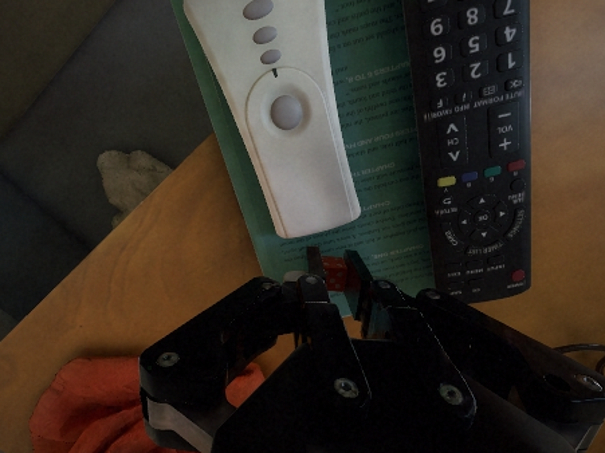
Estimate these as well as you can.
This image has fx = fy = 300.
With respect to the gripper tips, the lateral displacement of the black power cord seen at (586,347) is 18 centimetres right.
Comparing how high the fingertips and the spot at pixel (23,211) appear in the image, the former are lower.
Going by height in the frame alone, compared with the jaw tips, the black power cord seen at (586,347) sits lower.
